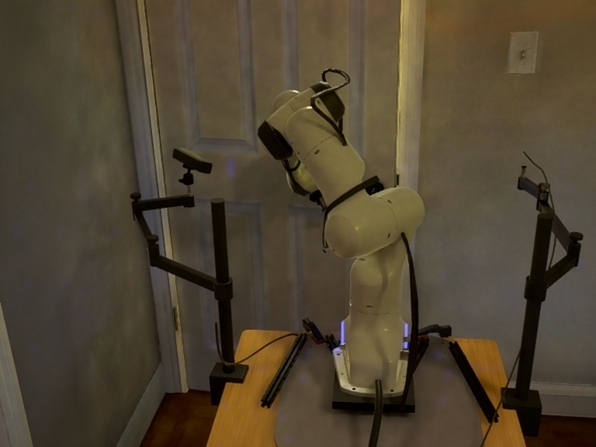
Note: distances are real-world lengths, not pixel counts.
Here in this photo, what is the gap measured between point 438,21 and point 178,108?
34.54 inches

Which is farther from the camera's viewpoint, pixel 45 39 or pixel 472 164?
pixel 472 164

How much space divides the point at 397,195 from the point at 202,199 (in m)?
1.108

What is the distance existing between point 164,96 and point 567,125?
129.6cm

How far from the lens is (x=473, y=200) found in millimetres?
2301

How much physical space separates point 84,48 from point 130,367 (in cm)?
109.0

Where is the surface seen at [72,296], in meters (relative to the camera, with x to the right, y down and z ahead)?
(-0.634, 0.206, 1.946)

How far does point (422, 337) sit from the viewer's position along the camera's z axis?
1.669 meters

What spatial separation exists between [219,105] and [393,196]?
0.995m

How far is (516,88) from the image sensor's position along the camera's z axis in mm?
2140

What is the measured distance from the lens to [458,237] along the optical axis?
2.361 m

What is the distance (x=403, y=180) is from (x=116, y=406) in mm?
1208

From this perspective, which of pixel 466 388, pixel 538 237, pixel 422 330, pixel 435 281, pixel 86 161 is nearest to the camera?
pixel 538 237

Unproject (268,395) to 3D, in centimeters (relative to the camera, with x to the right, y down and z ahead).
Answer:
(-6.3, 36.9, 148.6)

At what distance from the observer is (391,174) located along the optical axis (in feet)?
7.269

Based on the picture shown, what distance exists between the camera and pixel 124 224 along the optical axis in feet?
7.606

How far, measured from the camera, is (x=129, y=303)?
2.386 meters

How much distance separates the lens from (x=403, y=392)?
139.9 centimetres

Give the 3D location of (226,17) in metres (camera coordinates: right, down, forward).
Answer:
(-0.222, -0.637, 2.140)

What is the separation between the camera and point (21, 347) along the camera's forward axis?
5.506 ft

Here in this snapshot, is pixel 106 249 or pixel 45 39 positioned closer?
pixel 45 39

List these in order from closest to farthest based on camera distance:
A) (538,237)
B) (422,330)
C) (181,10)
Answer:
1. (538,237)
2. (422,330)
3. (181,10)

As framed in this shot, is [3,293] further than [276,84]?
No
